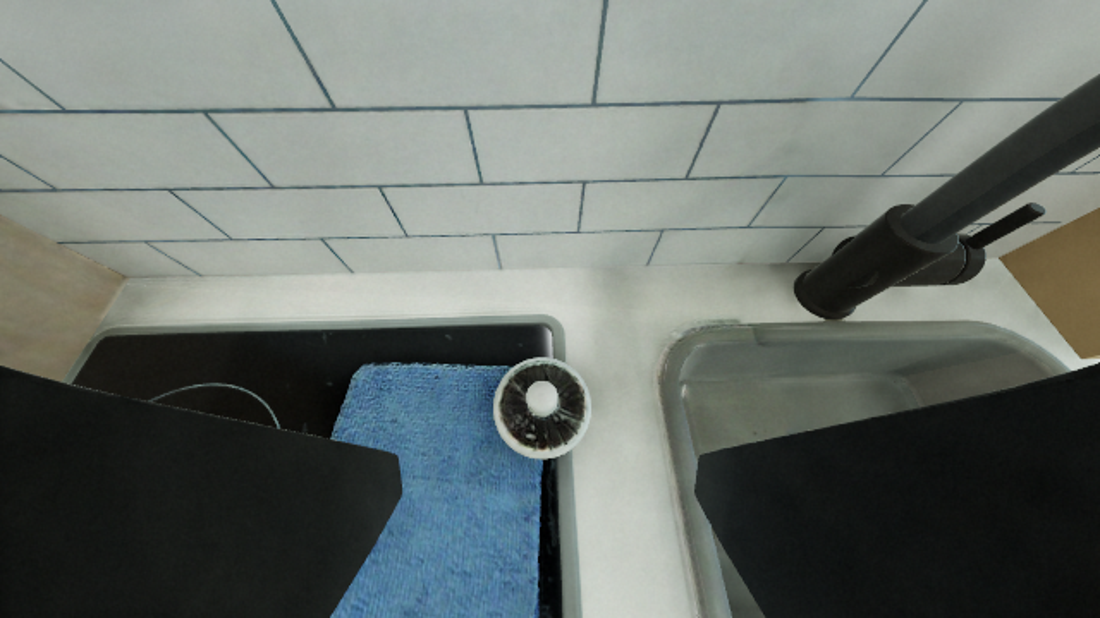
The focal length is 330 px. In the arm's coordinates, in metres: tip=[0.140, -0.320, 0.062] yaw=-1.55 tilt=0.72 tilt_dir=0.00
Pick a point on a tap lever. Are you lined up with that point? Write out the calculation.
Tap lever: pixel (970, 272)
Where the gripper would land if it went straight down: (546, 477)
Gap right in the picture ≈ 0.222 m
Gap up in the picture ≈ 0.096 m
Picture right, in the arm's axes = (cos(yaw), sin(yaw)) = (cos(-1.55), sin(-1.55)) = (0.021, -1.000)
Picture up, in the arm's axes = (-sin(yaw), cos(yaw)) = (1.000, 0.021)
Move = gap right · picture right + gap up · picture up = 0.222 · (0.021, -1.000) + 0.096 · (1.000, 0.021) = (0.101, -0.220) m
Target = tip + move = (0.140, -0.320) + (0.101, -0.220) = (0.241, -0.540) m
Distance to move = √(0.101² + (-0.220)²) = 0.242 m
Lined up (within 0.02 m)? 0.242 ≥ 0.02, so no
